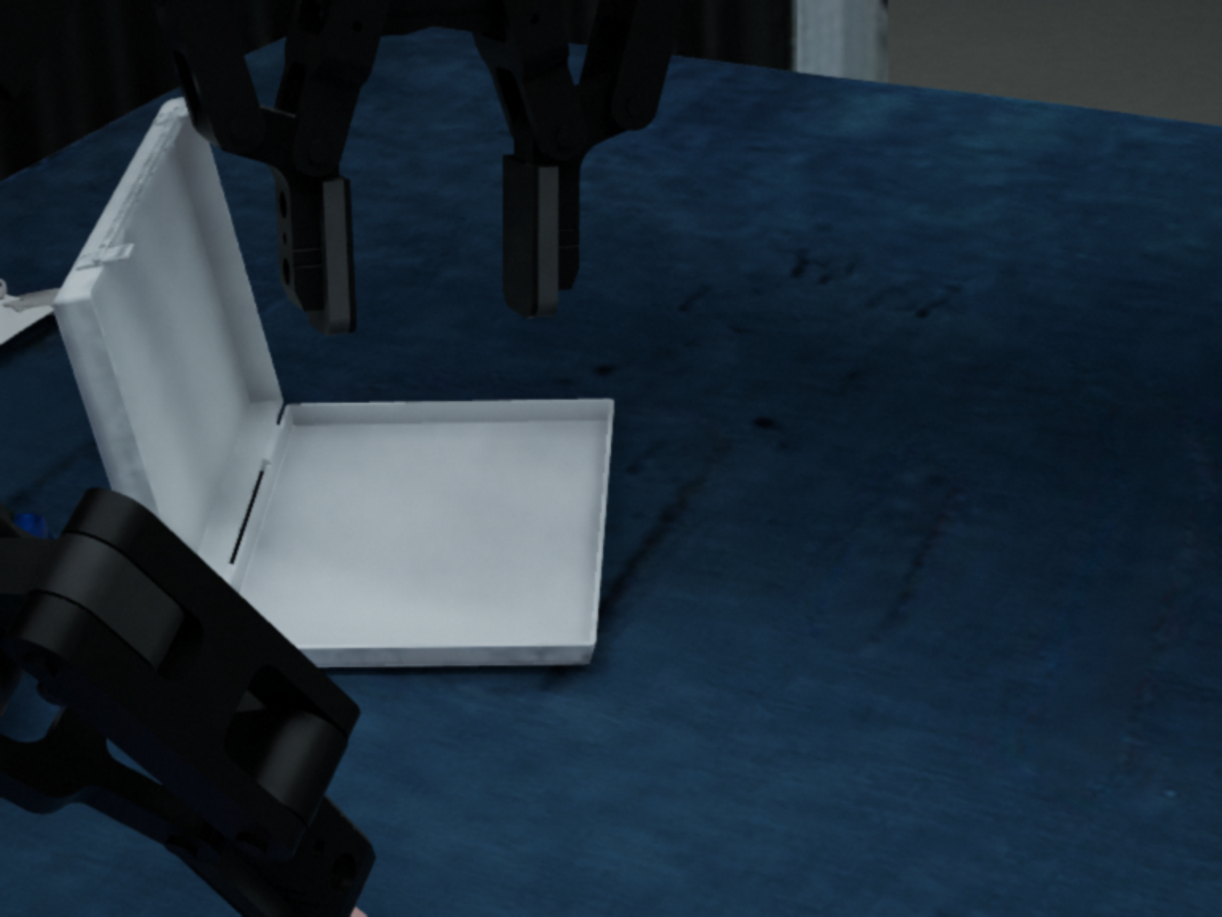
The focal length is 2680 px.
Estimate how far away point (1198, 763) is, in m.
0.609
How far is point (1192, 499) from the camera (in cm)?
72.4
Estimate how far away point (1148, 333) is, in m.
0.822
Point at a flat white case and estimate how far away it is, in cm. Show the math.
Location: (382, 564)
Edges: (76, 259), (596, 625)
Size in the image = √((596 − 76)² + (625 − 259)²) = 636 px
True size ≈ 15.8 cm
Distance = focal length × true size ÷ size in the image = 2680 × 15.8 ÷ 636 = 66.6 cm
